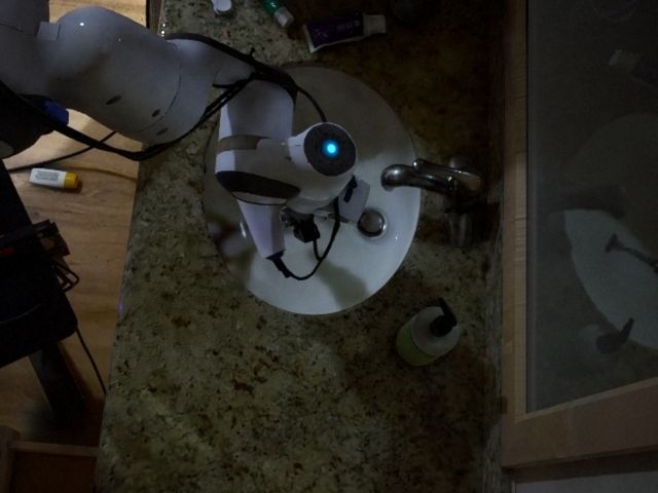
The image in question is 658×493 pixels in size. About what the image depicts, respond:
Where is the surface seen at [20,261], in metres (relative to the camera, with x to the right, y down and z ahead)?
(-0.486, 0.023, 1.394)

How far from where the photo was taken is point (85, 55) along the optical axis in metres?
0.825

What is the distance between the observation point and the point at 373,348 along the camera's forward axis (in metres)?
1.322

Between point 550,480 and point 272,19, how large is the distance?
0.838 m

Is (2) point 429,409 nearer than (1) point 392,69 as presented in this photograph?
Yes

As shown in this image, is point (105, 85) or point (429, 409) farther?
point (429, 409)

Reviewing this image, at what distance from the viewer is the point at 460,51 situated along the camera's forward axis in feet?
4.897

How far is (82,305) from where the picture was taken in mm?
2098

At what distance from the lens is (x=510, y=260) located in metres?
1.272

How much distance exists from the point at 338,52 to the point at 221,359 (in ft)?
1.776

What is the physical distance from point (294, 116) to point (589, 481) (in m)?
0.805

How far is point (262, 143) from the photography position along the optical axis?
3.652ft

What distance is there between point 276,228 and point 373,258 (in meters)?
0.322

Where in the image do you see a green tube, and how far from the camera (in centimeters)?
(278, 6), 143.6 centimeters

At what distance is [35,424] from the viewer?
2005mm

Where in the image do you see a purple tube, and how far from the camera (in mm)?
(356,31), 1450 mm

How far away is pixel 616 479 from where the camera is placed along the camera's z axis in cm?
93.3

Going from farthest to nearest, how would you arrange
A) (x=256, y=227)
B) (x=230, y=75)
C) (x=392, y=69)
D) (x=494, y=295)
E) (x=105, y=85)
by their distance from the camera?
(x=392, y=69)
(x=494, y=295)
(x=256, y=227)
(x=230, y=75)
(x=105, y=85)

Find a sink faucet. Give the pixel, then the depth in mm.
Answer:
(471, 179), 1311 mm

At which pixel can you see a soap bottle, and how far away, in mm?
[413, 336], 1223 mm

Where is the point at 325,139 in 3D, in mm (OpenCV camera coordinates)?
(-4, -134, 1101)
